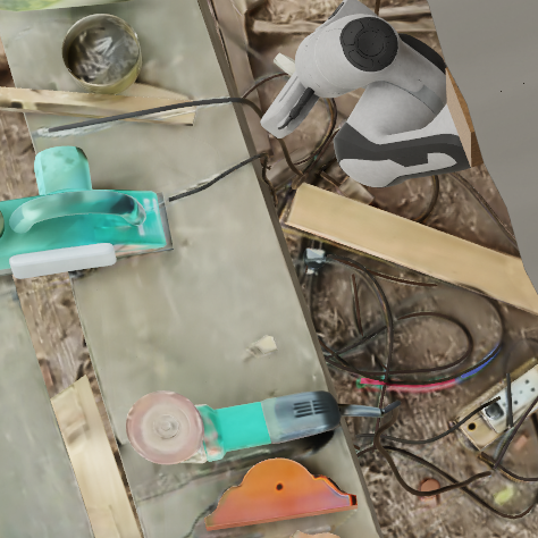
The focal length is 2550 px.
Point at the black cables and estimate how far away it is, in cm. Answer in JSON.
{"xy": [477, 369], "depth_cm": 414.6}
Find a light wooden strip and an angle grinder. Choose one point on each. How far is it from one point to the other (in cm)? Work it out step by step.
Light wooden strip: pixel (443, 254), depth ~ 418.9 cm
Angle grinder: pixel (154, 428), depth ~ 326.7 cm
Offset in the image plane ~ 46.5 cm
Depth offset = 418.9 - 326.7 = 92.2 cm
Total distance = sqrt(offset in the image plane**2 + depth offset**2) = sqrt(46.5**2 + 92.2**2) = 103.3 cm
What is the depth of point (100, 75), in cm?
350.7
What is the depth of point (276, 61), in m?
3.364
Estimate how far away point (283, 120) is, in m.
3.235
